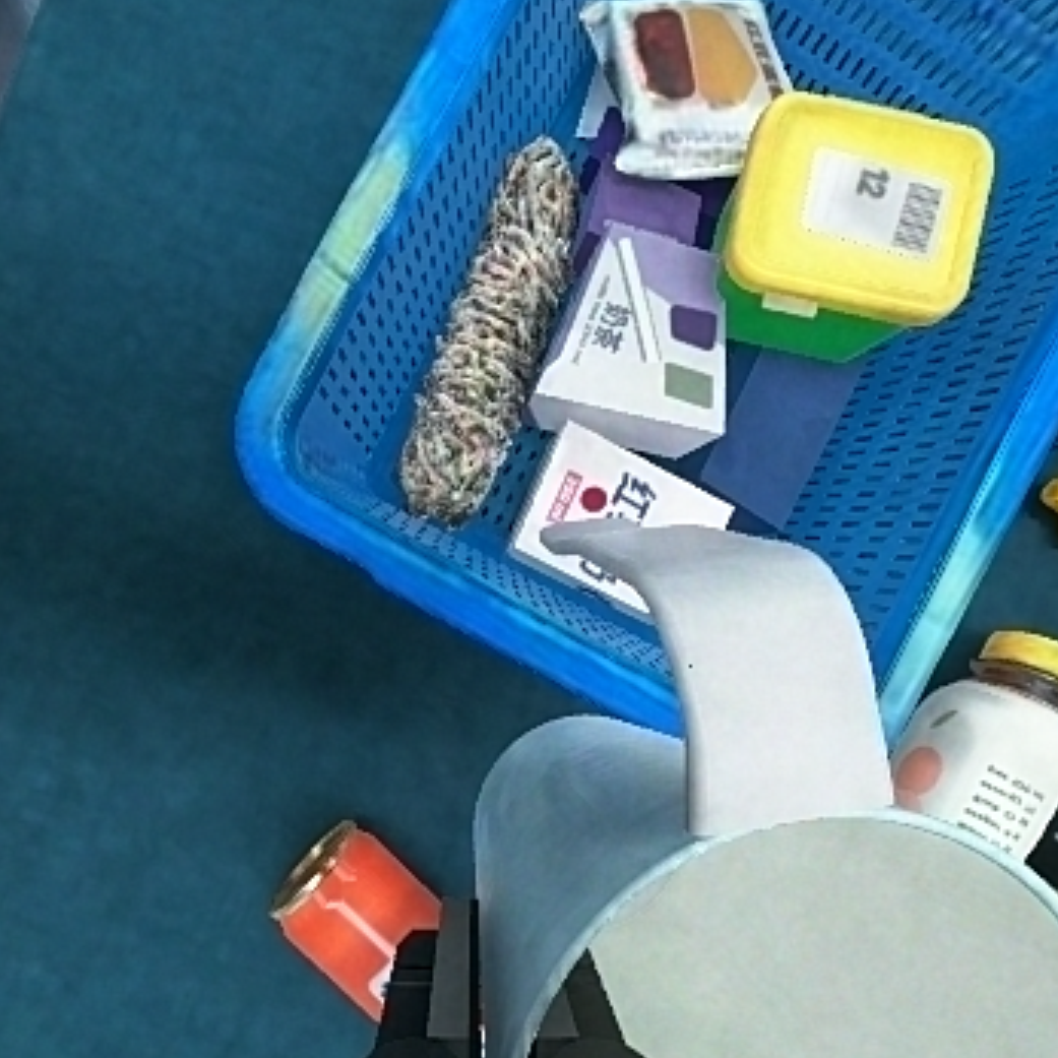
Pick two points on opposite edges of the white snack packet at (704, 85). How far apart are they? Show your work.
Actual size: about 8.1 cm
Opposite edges: (613, 92), (789, 80)
Size in pixels = sqrt((789 - 613)^2 + (92 - 80)^2) = 176 px
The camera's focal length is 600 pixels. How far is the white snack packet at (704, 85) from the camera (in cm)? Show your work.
Depth = focal length * actual size / size in pixels = 600 * 8.1 / 176 = 27.6 cm
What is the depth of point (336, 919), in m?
0.25
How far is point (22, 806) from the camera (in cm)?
29.1
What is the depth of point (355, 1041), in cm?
30.6
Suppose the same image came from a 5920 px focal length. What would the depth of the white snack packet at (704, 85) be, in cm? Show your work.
Depth = focal length * actual size / size in pixels = 5920 * 8.1 / 176 = 272.5 cm
